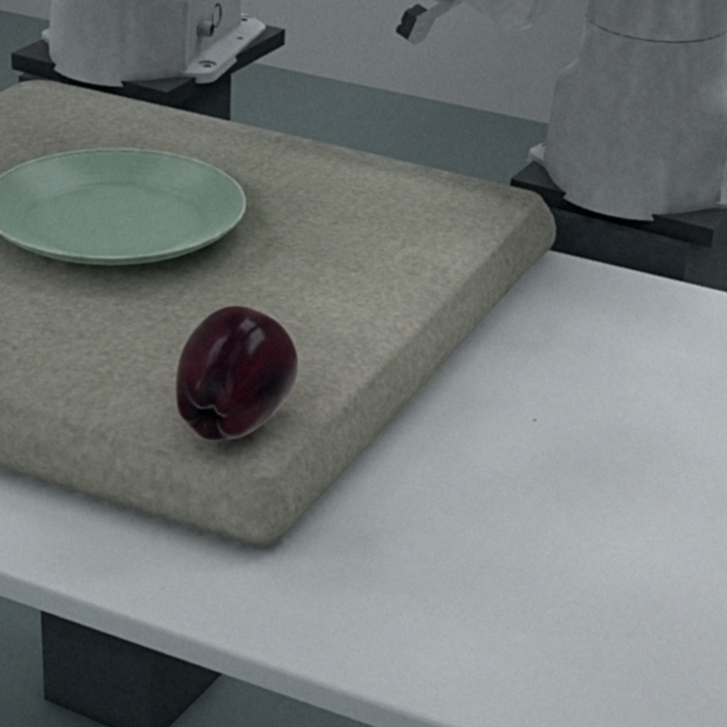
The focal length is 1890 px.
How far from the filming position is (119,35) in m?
1.648

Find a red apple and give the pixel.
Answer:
[252, 358]

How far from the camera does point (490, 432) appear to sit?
119.2 centimetres

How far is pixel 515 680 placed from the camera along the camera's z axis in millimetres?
978

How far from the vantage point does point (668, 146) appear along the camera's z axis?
4.747 feet

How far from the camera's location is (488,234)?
133.0 centimetres

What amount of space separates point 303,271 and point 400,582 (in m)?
0.285

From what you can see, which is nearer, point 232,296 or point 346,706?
point 346,706

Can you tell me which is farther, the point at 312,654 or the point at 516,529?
the point at 516,529

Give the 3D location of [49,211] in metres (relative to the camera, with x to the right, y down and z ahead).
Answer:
(-0.219, -0.106, 1.311)

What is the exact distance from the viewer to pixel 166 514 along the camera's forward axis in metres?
1.077

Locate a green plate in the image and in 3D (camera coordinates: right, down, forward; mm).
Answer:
[70, 213], at (-205, -105, 1311)

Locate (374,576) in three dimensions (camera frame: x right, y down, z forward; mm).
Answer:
(6, 119, 1051)

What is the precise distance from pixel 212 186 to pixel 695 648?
51.5cm

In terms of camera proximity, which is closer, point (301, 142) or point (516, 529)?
point (516, 529)

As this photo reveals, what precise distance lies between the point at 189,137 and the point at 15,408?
41.1cm

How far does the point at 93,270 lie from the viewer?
1.246m

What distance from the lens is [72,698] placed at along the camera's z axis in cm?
202.9

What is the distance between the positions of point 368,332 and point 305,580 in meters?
0.206
